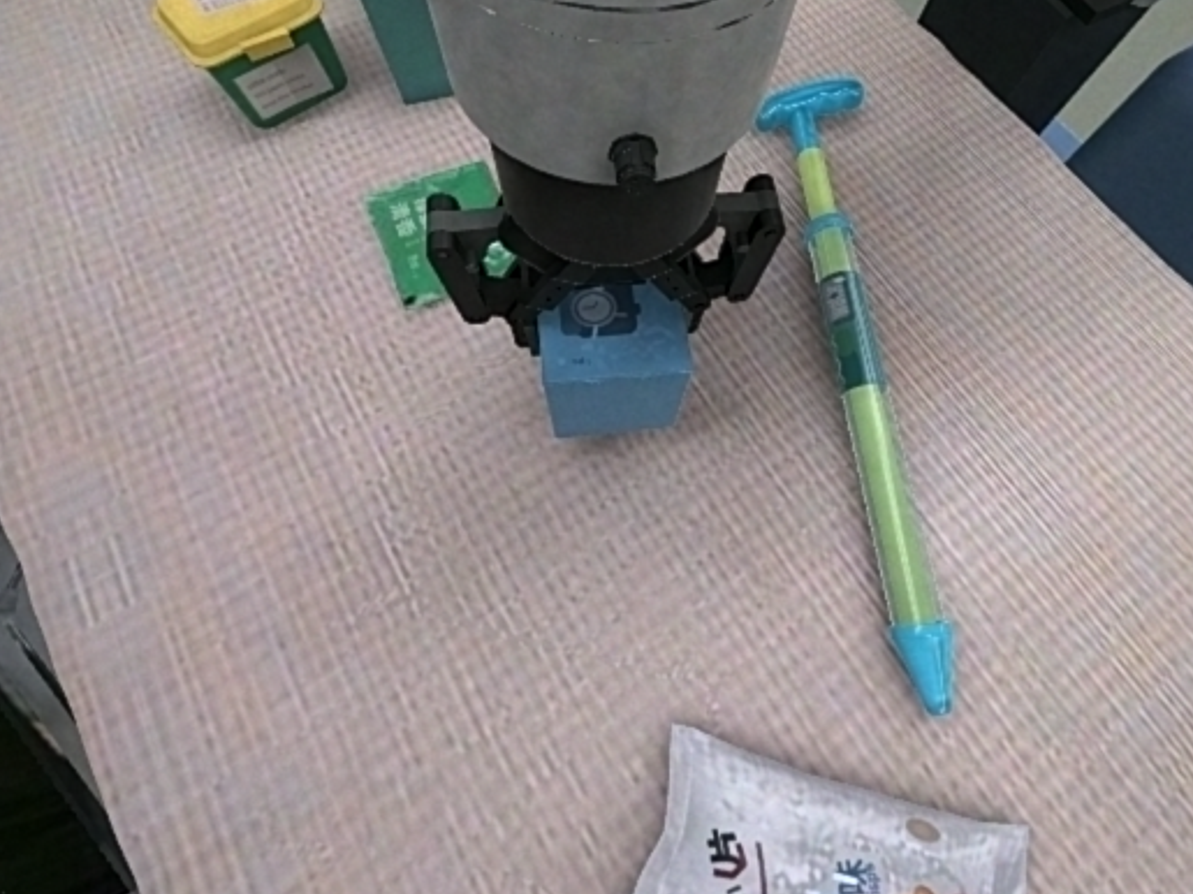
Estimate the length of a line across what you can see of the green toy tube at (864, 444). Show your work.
Actual size ≈ 38.4 cm
Edges: (805, 83), (898, 652)
Size in the image = √((898 − 805)² + (652 − 83)²) = 577 px
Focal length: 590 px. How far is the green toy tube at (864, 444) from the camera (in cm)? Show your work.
Depth = focal length × actual size / size in the image = 590 × 38.4 / 577 = 39.3 cm
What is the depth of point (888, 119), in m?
0.47
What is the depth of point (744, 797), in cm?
28.3
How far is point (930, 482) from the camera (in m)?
0.36
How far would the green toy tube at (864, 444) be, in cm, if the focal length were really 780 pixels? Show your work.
Depth = focal length × actual size / size in the image = 780 × 38.4 / 577 = 51.9 cm
